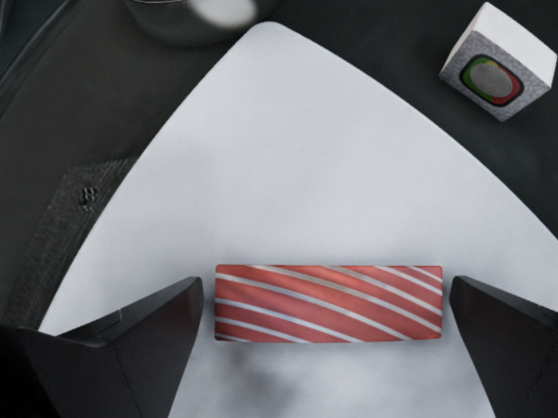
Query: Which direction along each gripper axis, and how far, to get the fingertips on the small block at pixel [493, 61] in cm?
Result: Right 6.1 cm, up 8.4 cm, forward 1.8 cm.
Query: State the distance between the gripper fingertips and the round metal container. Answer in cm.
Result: 11.6 cm.
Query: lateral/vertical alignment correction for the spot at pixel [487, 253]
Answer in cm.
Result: Right 6.3 cm, up 1.0 cm.
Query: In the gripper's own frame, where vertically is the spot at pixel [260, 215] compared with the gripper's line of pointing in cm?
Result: Up 2.2 cm.
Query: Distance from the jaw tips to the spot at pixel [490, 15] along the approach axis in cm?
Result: 1.8 cm.
